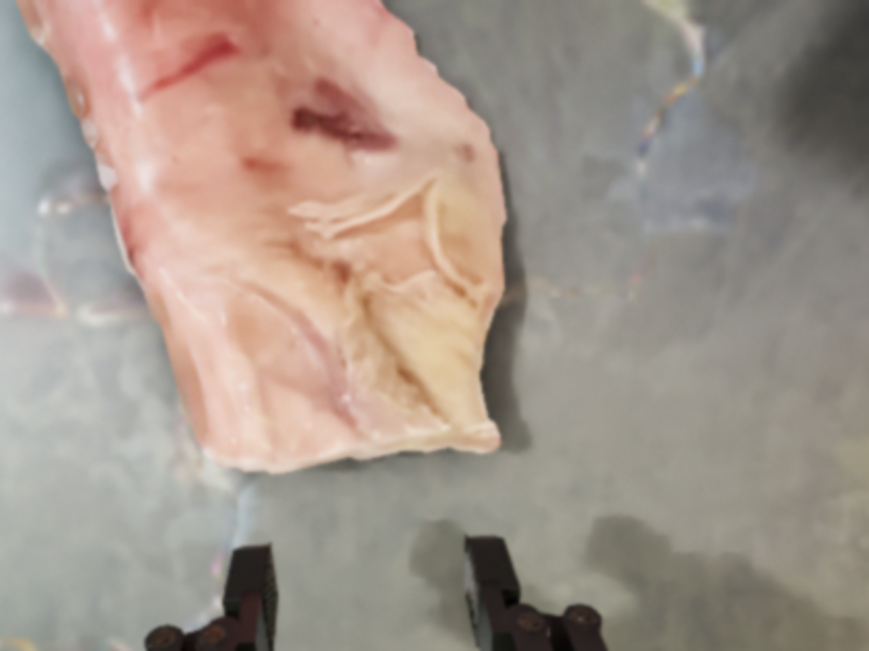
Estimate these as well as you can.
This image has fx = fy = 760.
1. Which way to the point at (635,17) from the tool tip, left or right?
Right.
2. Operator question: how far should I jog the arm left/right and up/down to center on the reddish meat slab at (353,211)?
0.003 m to the left, 0.066 m up.
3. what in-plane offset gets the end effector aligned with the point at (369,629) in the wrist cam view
0.002 m to the right, 0.058 m down.
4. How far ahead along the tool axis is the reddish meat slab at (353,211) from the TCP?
0.060 m.
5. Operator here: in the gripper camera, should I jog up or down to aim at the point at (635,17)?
Up.
